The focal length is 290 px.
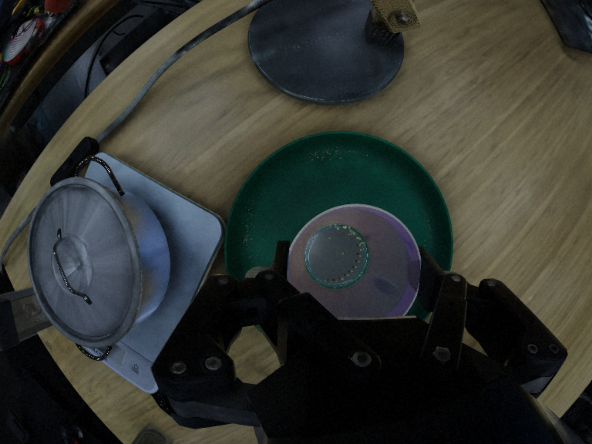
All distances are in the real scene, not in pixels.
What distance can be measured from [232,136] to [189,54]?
10.4cm

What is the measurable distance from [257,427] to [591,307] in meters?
0.455

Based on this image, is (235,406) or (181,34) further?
(181,34)

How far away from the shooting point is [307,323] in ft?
0.274

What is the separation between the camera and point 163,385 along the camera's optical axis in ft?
0.207

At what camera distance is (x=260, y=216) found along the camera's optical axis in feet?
0.765

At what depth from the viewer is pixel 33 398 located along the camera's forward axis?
12.78 inches

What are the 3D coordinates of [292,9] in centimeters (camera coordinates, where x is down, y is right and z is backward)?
(-20.4, -0.3, -22.3)

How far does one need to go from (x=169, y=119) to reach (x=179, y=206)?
89 mm

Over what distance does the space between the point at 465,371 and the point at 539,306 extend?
0.285m

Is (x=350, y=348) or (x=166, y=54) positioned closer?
(x=350, y=348)

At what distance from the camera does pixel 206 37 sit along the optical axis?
19.4 centimetres

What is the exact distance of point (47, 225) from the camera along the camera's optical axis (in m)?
0.157

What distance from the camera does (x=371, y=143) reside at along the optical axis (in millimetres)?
220

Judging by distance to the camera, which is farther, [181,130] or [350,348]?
[181,130]

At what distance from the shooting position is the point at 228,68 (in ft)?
0.768

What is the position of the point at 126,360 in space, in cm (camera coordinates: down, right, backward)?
(13.5, -16.5, -22.3)
